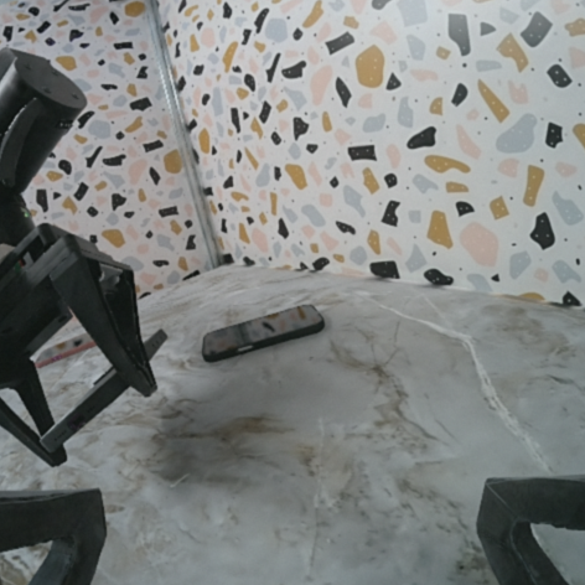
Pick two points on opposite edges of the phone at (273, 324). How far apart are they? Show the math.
Actual size ≈ 14.6 cm
Opposite edges: (204, 345), (317, 312)
Apparent size = √((317 − 204)² + (345 − 312)²) = 118 px
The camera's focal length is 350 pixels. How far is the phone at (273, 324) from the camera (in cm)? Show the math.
Depth = focal length × actual size ÷ apparent size = 350 × 14.6 ÷ 118 = 43.3 cm
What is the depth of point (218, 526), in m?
0.191
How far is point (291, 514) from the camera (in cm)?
18.9
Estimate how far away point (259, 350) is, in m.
0.404
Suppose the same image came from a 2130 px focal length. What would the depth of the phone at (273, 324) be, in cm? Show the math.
Depth = focal length × actual size ÷ apparent size = 2130 × 14.6 ÷ 118 = 263.5 cm
